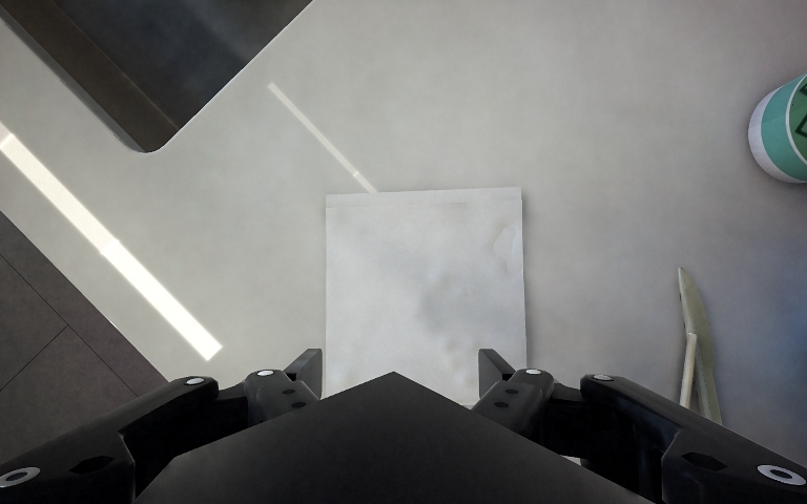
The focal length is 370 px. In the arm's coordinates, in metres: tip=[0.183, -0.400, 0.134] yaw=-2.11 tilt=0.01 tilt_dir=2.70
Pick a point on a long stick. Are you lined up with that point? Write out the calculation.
Long stick: pixel (690, 350)
Where the gripper would land: (401, 335)
Offset right in the picture ≈ 0.177 m
Offset up in the picture ≈ -0.007 m
Picture right, in the arm's axes = (cos(yaw), sin(yaw)) = (cos(-2.11), sin(-2.11)) = (-0.513, -0.858)
Picture up, in the arm's axes = (-sin(yaw), cos(yaw)) = (0.858, -0.513)
Move = offset right × picture right + offset up × picture up = 0.177 × (-0.513, -0.858) + (-0.007) × (0.858, -0.513) = (-0.097, -0.148) m
New position = tip + move = (0.183, -0.400) + (-0.097, -0.148) = (0.086, -0.548) m
Length of the move = √((-0.097)² + (-0.148)²) = 0.177 m
Lined up (within 0.02 m)? 0.177 ≥ 0.02, so no
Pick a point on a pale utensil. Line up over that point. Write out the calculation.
Pale utensil: pixel (705, 356)
Where the gripper would land: (401, 335)
Offset right in the picture ≈ 0.189 m
Offset up in the picture ≈ -0.012 m
Picture right, in the arm's axes = (cos(yaw), sin(yaw)) = (cos(-2.11), sin(-2.11)) = (-0.513, -0.858)
Picture up, in the arm's axes = (-sin(yaw), cos(yaw)) = (0.858, -0.513)
Move = offset right × picture right + offset up × picture up = 0.189 × (-0.513, -0.858) + (-0.012) × (0.858, -0.513) = (-0.107, -0.156) m
New position = tip + move = (0.183, -0.400) + (-0.107, -0.156) = (0.076, -0.556) m
Length of the move = √((-0.107)² + (-0.156)²) = 0.189 m
Lined up before moving (within 0.02 m)? 0.189 ≥ 0.02, so no
